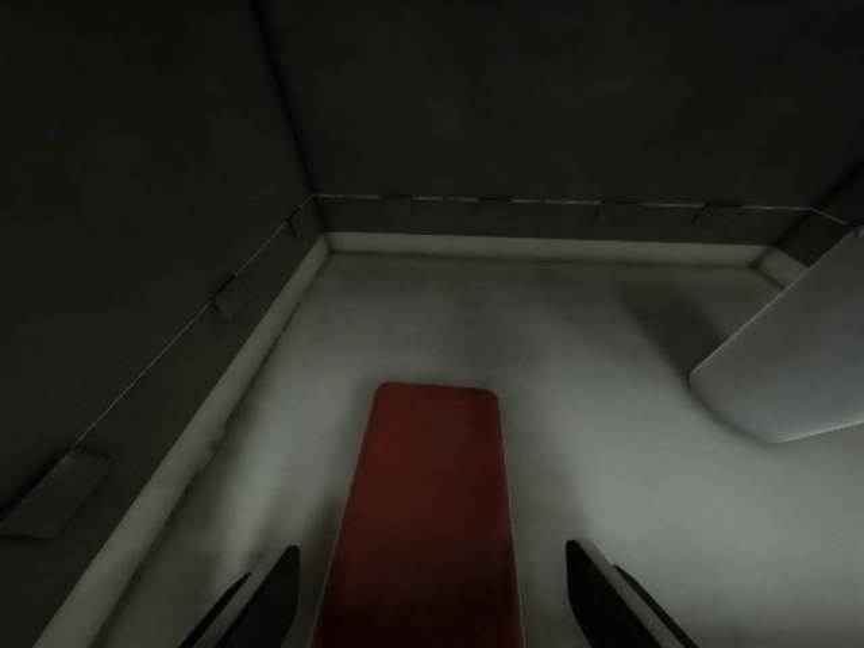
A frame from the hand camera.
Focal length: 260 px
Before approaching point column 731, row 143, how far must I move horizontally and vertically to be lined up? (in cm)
22.7 to the right and 22.5 up
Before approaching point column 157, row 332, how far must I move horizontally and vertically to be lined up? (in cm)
12.0 to the left and 7.6 up
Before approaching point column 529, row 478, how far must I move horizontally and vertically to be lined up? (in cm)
5.0 to the right and 0.2 up
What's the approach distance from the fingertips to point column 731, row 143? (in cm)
7.8
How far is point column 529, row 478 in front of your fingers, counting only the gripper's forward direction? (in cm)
3.8
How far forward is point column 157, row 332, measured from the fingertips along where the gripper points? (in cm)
0.8
